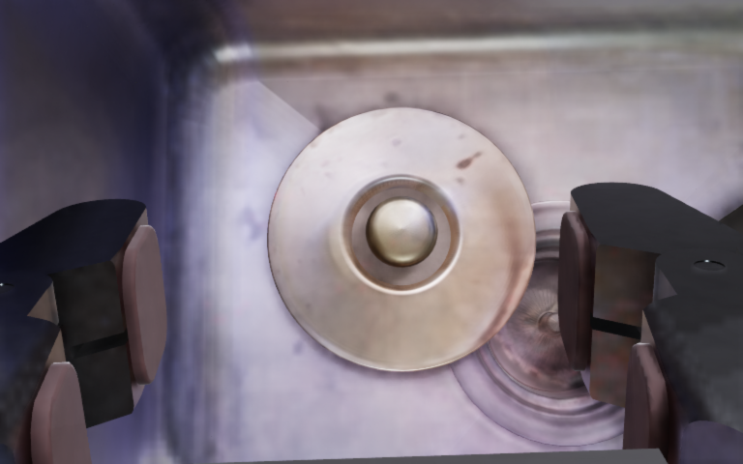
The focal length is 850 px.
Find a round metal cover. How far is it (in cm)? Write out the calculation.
Pixel: (425, 270)
Endpoints: (267, 239), (535, 239)
Span in pixels = 535 - 267 = 268 px
Physical span ≈ 12.5 cm
Depth = focal length · physical span / span in pixels = 850 · 12.5 / 268 = 39.6 cm
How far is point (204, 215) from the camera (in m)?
0.402
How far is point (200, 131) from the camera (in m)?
0.409
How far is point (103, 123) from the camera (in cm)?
33.0
